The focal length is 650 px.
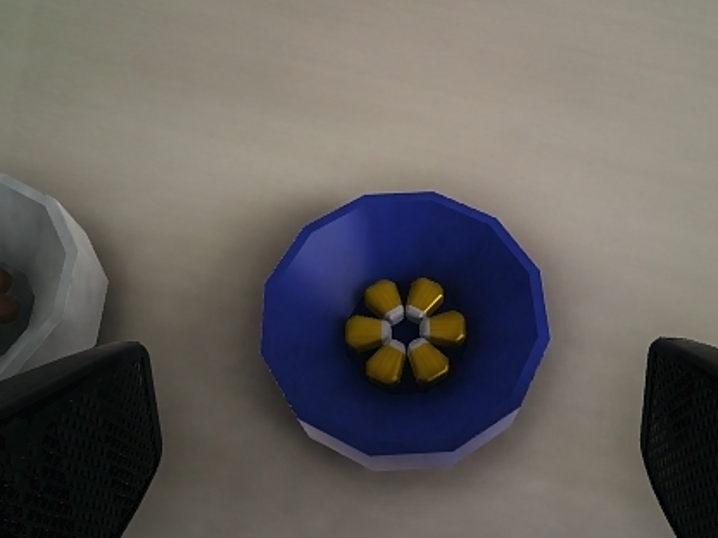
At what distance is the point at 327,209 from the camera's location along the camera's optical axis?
16.9 centimetres

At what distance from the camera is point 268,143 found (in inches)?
7.09

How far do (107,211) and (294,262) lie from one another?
0.062m

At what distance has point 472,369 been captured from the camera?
0.447ft

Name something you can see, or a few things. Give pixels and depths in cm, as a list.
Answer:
- yellow tapered block (420, 299): 14.4 cm

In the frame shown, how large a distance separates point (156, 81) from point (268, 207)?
0.056 meters

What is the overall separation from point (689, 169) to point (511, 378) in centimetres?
8.5

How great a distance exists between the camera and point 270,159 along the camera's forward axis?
178mm

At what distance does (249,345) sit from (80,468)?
66 mm

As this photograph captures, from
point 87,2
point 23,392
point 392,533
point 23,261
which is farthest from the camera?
point 87,2

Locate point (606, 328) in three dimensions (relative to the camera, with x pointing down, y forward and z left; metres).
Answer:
(0.014, 0.147, -0.058)

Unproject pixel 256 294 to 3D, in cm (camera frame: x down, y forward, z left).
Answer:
(0.6, 15.9, 2.4)

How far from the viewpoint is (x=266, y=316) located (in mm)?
135

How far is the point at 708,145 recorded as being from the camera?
169 millimetres

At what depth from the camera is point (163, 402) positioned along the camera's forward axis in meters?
0.149

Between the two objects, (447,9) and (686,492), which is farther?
(447,9)

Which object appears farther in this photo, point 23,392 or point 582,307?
point 582,307

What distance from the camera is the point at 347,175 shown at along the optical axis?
173mm
